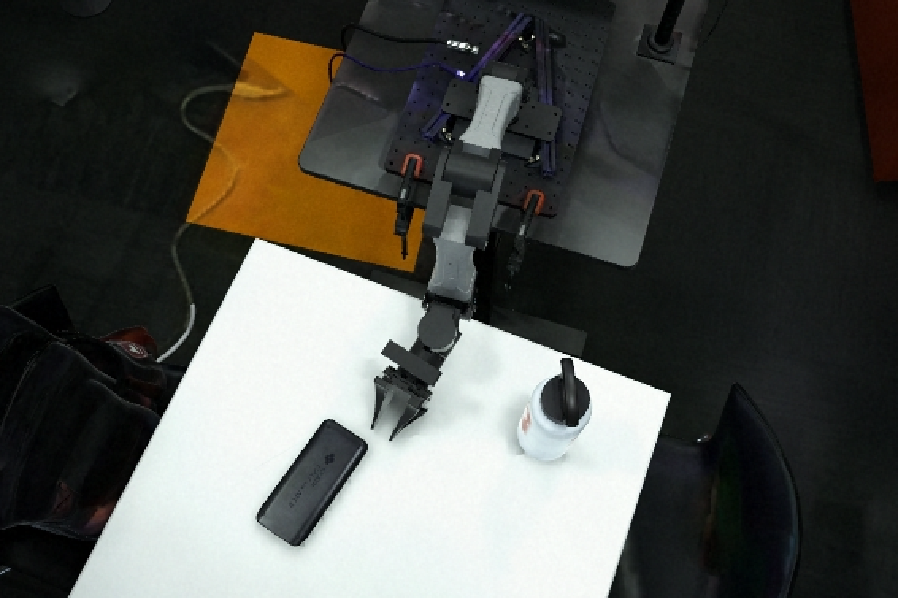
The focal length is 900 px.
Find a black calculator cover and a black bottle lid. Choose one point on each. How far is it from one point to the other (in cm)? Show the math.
Black calculator cover: at (327, 478), depth ≈ 140.3 cm
Black bottle lid: at (567, 389), depth ≈ 120.5 cm
Gap across the image ≈ 39.2 cm
Depth gap = 140.3 - 120.5 = 19.8 cm
Distance = √(gap across the image² + depth gap²) = √(39.2² + 19.8²) = 43.9 cm
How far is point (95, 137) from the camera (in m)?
2.414
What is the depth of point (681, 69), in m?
1.631
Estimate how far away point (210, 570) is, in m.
1.363
